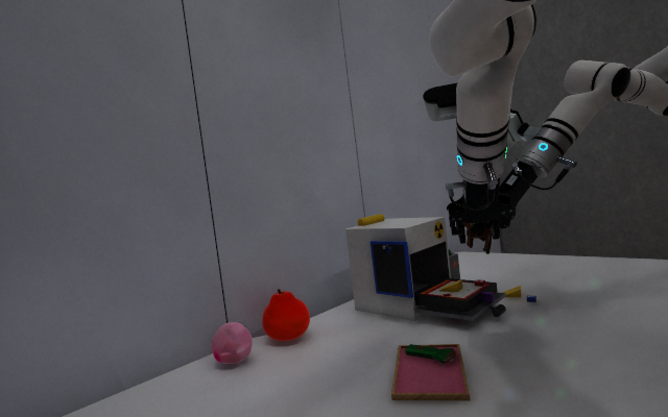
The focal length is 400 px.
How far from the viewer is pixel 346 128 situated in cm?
96.3

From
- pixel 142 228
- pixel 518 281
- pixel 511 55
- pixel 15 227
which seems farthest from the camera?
pixel 518 281

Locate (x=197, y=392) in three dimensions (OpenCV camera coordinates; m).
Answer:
(-0.191, 0.258, 0.560)

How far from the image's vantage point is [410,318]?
734 millimetres

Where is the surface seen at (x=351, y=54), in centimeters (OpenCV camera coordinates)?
(4.3, -38.1, 98.9)

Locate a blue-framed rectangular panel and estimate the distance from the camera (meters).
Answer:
(398, 271), 0.713 meters

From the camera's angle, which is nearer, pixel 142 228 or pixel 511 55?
pixel 511 55

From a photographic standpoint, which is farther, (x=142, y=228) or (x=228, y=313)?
(x=228, y=313)

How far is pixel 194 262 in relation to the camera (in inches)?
27.00

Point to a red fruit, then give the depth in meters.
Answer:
[286, 309], 0.691 meters

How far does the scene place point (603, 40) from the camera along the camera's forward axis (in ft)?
4.027

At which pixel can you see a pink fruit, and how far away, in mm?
(229, 343), 617 mm

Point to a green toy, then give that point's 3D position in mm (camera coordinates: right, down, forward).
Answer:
[451,353], at (162, 201, 552)

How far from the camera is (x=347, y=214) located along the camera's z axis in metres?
0.952

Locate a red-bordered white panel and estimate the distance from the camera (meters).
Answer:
[473,289], 0.727 meters

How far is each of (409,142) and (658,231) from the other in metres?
0.796

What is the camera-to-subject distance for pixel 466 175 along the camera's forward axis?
20.00 inches

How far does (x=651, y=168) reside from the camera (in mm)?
1186

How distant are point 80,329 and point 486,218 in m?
0.598

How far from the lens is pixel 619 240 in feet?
4.151

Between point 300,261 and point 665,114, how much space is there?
2.525 ft

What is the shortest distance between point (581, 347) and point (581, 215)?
3.042 ft
